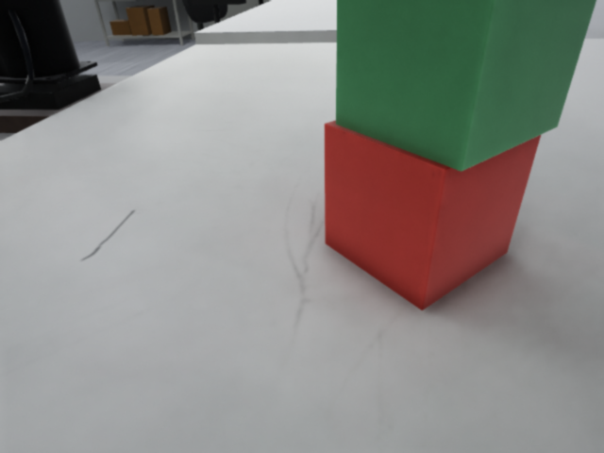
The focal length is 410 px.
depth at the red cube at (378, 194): 13.1 centimetres
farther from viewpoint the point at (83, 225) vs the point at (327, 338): the point at (83, 225)
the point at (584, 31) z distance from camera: 11.4 centimetres
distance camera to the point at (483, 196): 12.6 centimetres
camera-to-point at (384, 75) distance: 11.5 centimetres
